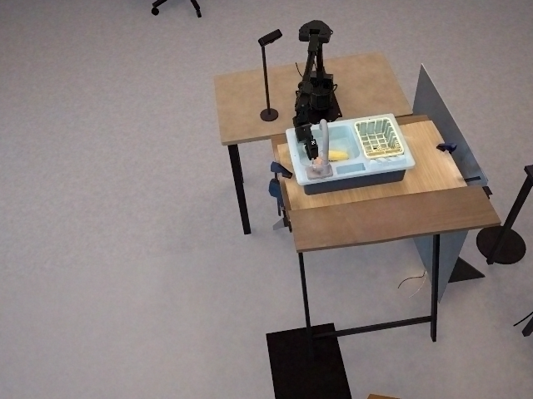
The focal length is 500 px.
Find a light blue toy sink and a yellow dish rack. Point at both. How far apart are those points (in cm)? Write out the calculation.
Light blue toy sink: at (358, 172), depth ≈ 162.0 cm
Yellow dish rack: at (387, 152), depth ≈ 167.5 cm
Gap across the image ≈ 12.8 cm
Depth gap = 167.5 − 162.0 = 5.5 cm
Distance = √(gap across the image² + depth gap²) = √(12.8² + 5.5²) = 13.9 cm
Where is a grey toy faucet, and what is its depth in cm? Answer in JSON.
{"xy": [325, 169], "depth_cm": 159.6}
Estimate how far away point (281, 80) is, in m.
2.203
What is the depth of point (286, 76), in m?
2.220
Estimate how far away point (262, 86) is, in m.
2.187
